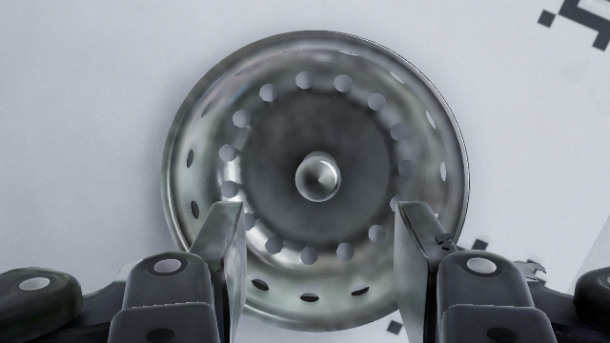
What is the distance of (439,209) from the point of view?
0.181 meters

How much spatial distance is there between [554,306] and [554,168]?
10.9 centimetres

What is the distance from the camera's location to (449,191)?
0.566ft

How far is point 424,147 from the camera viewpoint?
0.187 meters

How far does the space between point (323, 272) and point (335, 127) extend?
0.045 meters

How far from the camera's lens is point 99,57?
196 millimetres

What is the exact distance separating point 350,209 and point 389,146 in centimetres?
2.3

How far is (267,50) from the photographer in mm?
163

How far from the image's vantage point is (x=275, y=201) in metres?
0.198

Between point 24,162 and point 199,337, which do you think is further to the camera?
point 24,162

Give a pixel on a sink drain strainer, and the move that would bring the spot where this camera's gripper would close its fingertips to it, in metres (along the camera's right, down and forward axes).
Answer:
(290, 163), offset (-0.007, -0.017, 0.051)

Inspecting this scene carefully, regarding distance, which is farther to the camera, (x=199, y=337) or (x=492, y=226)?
(x=492, y=226)

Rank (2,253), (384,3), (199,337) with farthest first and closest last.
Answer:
(2,253) → (384,3) → (199,337)

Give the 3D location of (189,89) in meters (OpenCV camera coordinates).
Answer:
(-0.035, -0.025, 0.196)

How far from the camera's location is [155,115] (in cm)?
19.8

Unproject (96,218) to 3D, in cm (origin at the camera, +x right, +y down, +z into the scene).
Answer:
(-6.7, 1.5, 20.6)

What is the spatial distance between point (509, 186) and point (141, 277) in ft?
0.445

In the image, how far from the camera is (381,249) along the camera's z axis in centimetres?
19.5
